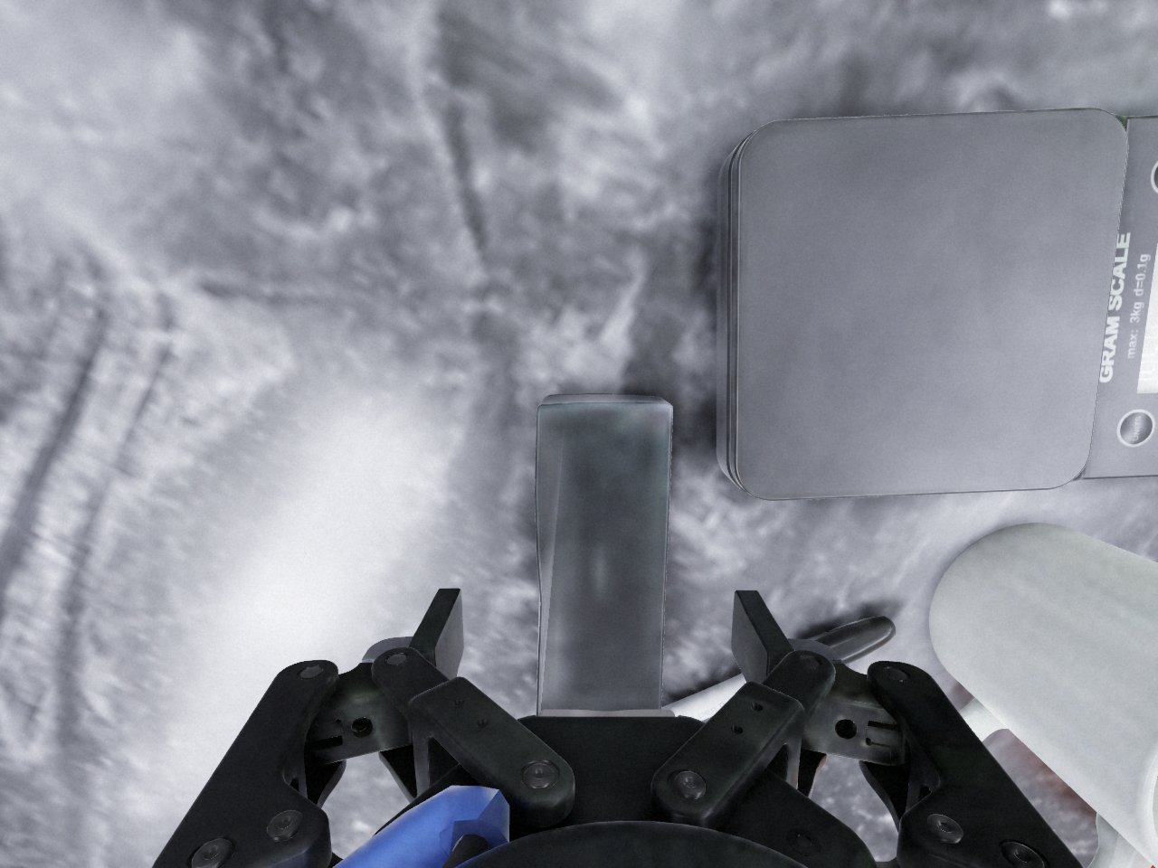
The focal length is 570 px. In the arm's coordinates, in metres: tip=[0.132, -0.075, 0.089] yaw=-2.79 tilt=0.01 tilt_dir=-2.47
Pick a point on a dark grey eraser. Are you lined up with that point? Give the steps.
Dark grey eraser: pixel (583, 508)
Where the gripper would land: (595, 587)
Gap right in the image: about -0.005 m
Gap up in the image: about 0.031 m
Image right, in the arm's axes = (cos(yaw), sin(yaw)) = (cos(-2.79), sin(-2.79)) = (-0.939, -0.344)
Image up, in the arm's axes = (-sin(yaw), cos(yaw)) = (0.344, -0.939)
Move = gap right * image right + gap up * image up = -0.005 * (-0.939, -0.344) + 0.031 * (0.344, -0.939) = (0.015, -0.027) m
New position = tip + move = (0.132, -0.075) + (0.015, -0.027) = (0.147, -0.102) m
Distance to move = sqrt(0.015^2 + (-0.027)^2) = 0.031 m
Lined up (within 0.02 m)? 0.031 >= 0.02, so no
